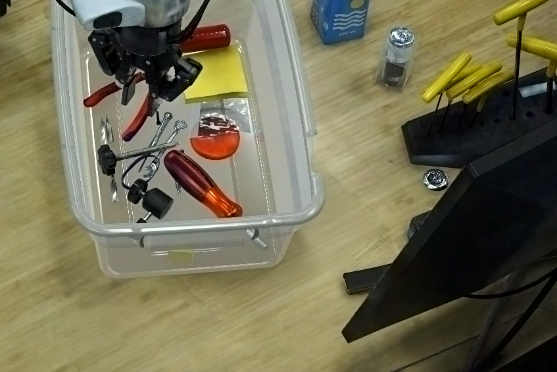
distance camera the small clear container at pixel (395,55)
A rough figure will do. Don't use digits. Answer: two hundred six centimetres
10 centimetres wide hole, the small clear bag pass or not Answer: yes
